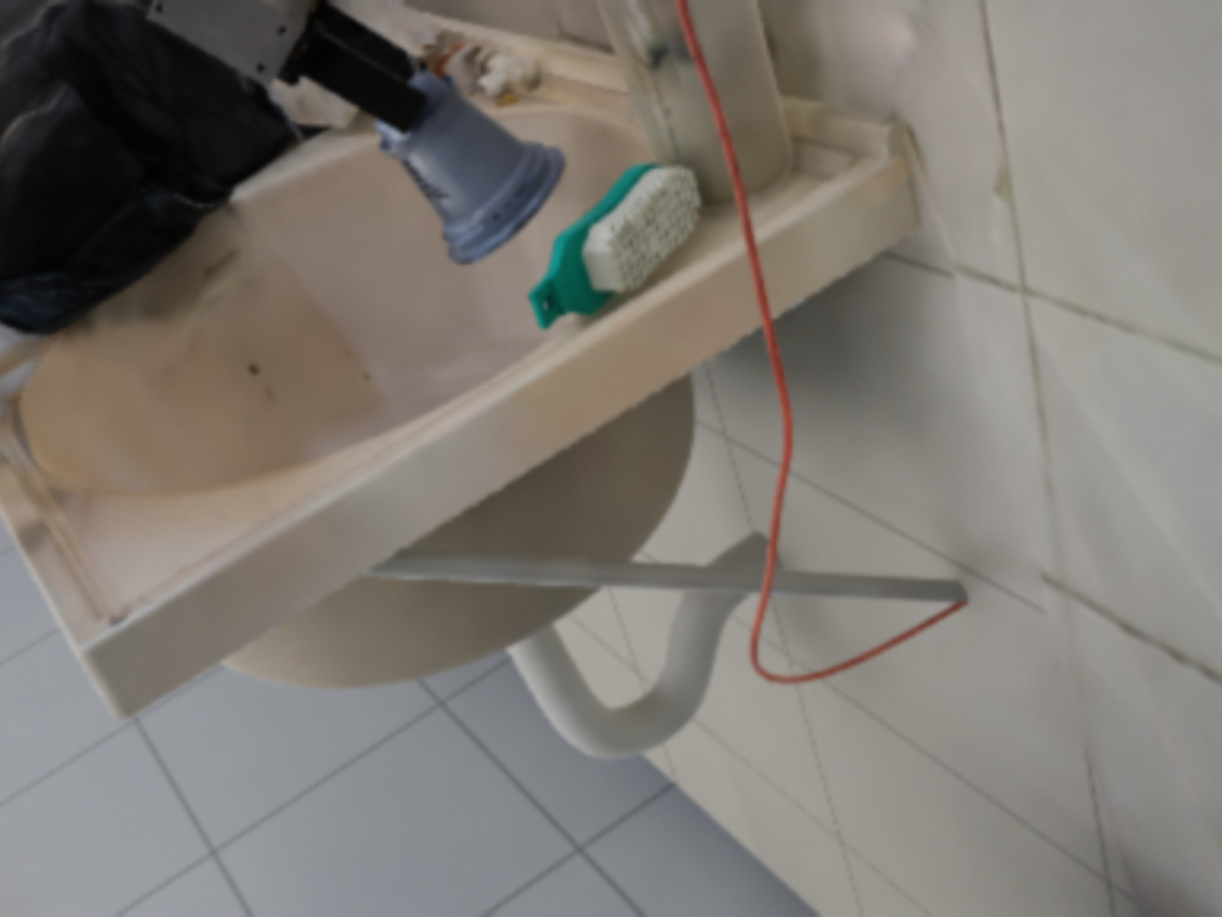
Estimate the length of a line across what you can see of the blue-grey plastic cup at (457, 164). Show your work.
Actual size ≈ 9.8 cm
Opposite edges: (410, 126), (528, 223)
Size in pixels = √((528 - 410)² + (223 - 126)²) = 153 px
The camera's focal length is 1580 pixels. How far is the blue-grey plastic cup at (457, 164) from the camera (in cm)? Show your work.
Depth = focal length · actual size / size in pixels = 1580 · 9.8 / 153 = 101.2 cm
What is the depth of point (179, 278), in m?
1.240
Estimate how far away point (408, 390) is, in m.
1.305
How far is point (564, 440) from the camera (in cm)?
83.6
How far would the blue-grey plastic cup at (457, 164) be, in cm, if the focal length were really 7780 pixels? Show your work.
Depth = focal length · actual size / size in pixels = 7780 · 9.8 / 153 = 498.3 cm
